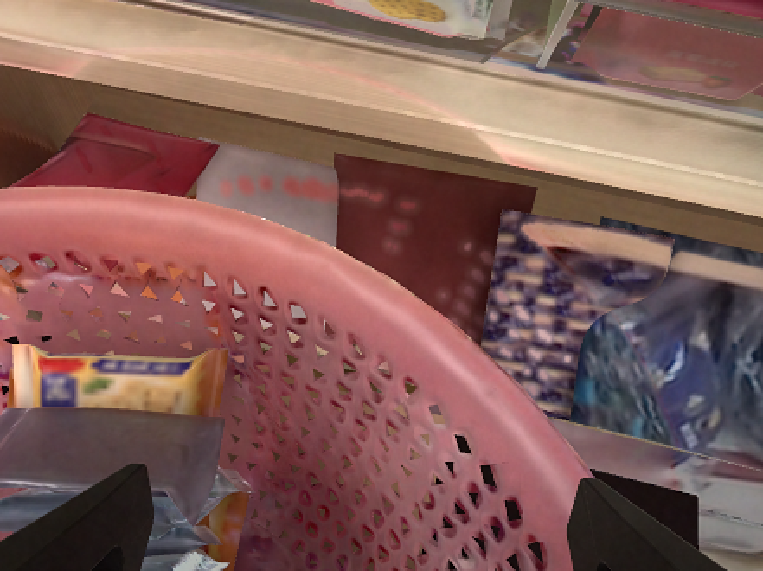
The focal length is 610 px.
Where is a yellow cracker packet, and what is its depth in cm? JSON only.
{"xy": [166, 381], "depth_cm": 24.6}
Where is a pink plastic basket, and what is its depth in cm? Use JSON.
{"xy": [365, 298], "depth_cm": 20.9}
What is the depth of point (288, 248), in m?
0.217
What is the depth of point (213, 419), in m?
0.246
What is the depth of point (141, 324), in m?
0.260
